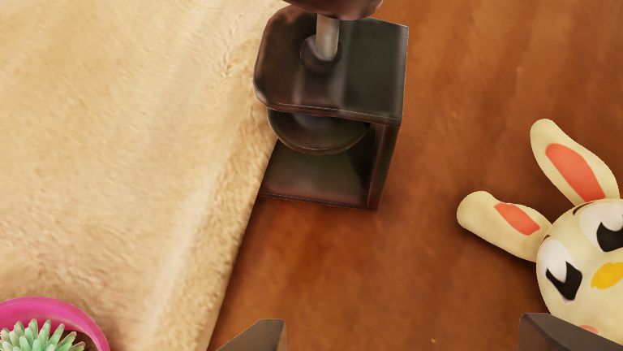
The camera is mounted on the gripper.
| the black clamp observed depth (centimetres) | 24.2 |
| end-effector offset to the point at 109,71 (centimetres; use signs: + is right and up and forward) | (-11.8, 2.4, 22.3) |
| the black clamp up/down from approach axis (gripper frame) (centimetres; positive means up) | 3.4 |
